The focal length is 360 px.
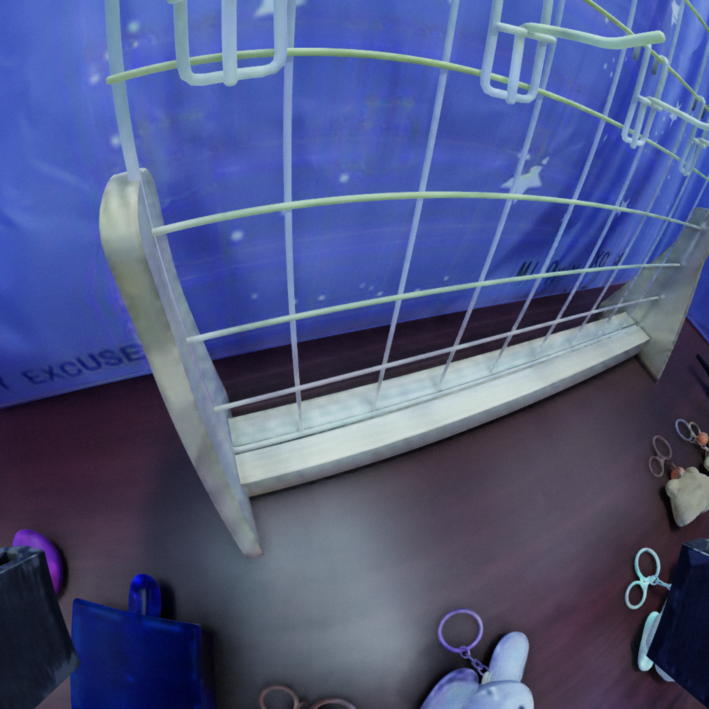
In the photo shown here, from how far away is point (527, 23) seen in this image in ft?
0.23

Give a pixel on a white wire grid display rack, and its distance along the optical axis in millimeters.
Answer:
(271, 435), 214 millimeters

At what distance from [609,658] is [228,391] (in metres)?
0.36

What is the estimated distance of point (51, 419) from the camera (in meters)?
0.23

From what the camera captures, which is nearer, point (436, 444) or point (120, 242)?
point (120, 242)

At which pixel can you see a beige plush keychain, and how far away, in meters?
(693,495), 0.187 meters

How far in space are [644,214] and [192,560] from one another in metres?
0.38

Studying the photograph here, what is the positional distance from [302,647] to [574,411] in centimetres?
28.8

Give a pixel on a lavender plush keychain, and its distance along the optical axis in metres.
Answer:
(449,690), 0.121 metres

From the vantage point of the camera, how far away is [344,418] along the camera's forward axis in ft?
0.75

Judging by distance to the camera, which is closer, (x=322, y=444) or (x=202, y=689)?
(x=202, y=689)

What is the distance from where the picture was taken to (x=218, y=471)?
0.14 meters

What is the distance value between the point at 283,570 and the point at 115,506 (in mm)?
125

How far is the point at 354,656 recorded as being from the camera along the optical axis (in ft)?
0.50

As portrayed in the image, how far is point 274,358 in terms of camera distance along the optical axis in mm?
295

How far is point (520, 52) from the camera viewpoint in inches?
3.13

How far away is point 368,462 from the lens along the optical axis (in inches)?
8.99

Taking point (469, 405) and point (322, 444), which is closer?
point (322, 444)

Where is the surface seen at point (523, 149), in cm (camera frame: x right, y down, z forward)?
(7.2, -8.7, 12.1)

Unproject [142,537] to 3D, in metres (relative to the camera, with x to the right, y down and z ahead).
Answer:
(-0.139, 0.120, 0.182)
